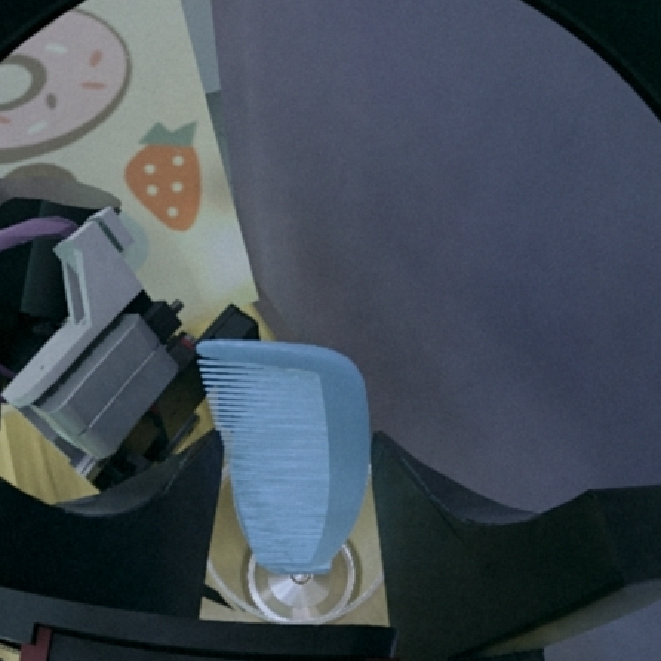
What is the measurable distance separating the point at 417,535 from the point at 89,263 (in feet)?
0.391

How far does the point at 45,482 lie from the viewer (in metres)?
0.322

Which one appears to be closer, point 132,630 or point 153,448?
point 132,630

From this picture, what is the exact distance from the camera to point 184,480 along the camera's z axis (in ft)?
0.329

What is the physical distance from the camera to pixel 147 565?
0.073 meters

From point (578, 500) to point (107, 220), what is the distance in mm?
140

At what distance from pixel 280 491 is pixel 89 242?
119mm

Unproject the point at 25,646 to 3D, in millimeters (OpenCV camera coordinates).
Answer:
(-25, 24, 24)

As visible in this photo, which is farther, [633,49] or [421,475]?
[421,475]

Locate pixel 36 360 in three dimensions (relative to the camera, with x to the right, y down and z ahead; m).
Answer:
(-0.099, 0.007, 0.131)

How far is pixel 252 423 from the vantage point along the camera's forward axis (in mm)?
141

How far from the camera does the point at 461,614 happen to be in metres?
0.063

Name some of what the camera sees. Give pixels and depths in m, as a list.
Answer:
- blue comb (291, 491): 0.174 m

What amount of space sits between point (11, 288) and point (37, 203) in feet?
0.140

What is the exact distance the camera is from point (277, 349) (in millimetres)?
115

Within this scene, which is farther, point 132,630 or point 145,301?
point 145,301

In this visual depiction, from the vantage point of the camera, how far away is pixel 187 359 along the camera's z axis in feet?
0.614

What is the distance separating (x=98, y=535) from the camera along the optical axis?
56mm
